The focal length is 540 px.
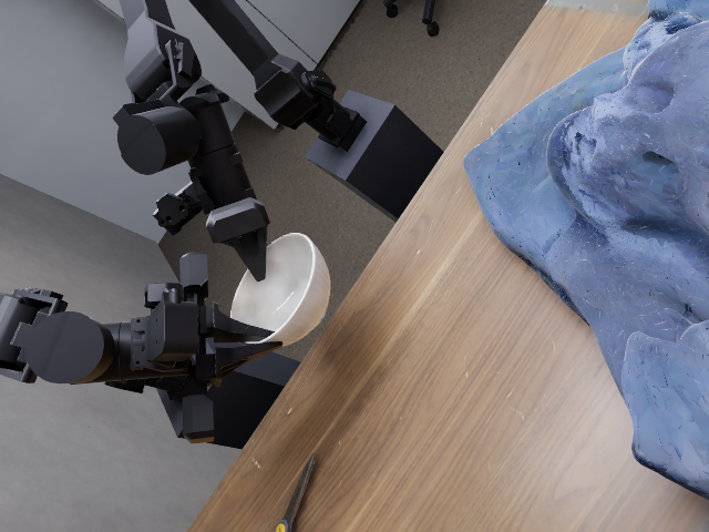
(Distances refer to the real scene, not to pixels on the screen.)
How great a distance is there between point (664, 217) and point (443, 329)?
0.27 meters

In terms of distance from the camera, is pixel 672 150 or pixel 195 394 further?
pixel 195 394

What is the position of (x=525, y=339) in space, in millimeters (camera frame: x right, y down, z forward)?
(173, 75, 542)

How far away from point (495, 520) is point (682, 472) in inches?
7.49

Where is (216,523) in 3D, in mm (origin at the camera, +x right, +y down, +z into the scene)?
(-190, 354, 738)

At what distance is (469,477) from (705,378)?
25.7 cm

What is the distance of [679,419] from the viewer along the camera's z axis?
35.5 centimetres

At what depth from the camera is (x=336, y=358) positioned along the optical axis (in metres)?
0.71

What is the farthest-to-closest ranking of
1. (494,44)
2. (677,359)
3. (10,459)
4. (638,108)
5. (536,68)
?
1. (494,44)
2. (10,459)
3. (536,68)
4. (638,108)
5. (677,359)

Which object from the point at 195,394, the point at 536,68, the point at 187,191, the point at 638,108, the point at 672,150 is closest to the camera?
the point at 672,150

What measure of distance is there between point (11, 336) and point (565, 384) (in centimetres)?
50.6

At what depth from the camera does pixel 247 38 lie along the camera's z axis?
742 millimetres

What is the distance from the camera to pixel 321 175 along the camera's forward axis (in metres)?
2.43

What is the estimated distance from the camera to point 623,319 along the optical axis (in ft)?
1.44

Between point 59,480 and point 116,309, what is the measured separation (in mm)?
1024

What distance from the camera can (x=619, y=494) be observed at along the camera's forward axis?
437 millimetres

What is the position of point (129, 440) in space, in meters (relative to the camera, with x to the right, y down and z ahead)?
(-0.627, 0.486, 1.495)

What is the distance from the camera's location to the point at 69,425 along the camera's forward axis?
140.6cm

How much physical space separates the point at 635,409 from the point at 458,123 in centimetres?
174.0

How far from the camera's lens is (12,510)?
108.8 cm

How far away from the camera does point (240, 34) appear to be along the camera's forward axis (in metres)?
0.74

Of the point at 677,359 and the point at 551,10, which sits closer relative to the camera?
the point at 677,359

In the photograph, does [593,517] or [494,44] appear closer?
[593,517]
